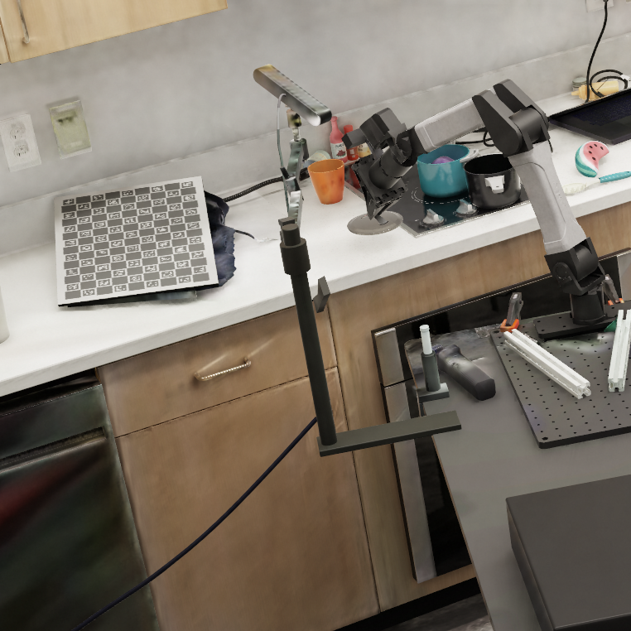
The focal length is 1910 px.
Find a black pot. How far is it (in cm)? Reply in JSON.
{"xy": [502, 190], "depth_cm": 378.5}
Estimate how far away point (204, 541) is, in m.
3.789
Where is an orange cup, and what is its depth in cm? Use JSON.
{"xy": [328, 185], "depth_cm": 402.5}
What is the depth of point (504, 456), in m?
3.145
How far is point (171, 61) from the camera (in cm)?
407.7
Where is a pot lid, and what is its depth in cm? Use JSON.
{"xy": [378, 222], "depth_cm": 377.7}
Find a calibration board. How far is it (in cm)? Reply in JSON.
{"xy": [112, 248], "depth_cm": 383.6}
